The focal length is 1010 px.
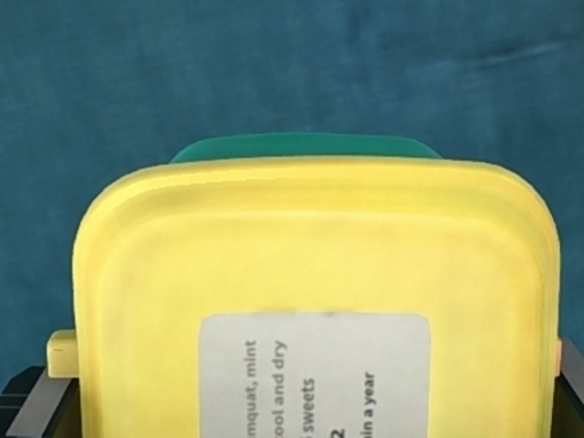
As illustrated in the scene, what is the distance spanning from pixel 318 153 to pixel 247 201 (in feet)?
0.129

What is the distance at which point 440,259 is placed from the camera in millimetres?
141

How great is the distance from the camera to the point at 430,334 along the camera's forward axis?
0.144 meters

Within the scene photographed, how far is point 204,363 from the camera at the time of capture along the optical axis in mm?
144

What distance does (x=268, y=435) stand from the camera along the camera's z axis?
148mm

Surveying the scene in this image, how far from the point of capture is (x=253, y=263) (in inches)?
5.55

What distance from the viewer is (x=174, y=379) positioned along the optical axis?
0.145 metres

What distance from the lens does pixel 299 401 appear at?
0.146m

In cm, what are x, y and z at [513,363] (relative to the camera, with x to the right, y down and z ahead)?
(3.2, 2.1, 14.6)

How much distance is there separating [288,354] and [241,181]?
2.6 centimetres

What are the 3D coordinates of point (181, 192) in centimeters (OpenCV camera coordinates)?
(-1.5, -0.4, 14.2)

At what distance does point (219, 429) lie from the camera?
5.79 inches

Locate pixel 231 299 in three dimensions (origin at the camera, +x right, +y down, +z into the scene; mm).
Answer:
(-9, 11, 142)

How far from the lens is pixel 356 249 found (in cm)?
14.1

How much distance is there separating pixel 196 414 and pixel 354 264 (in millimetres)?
32

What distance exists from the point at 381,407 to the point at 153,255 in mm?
40

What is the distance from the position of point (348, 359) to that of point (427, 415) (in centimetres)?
1.5
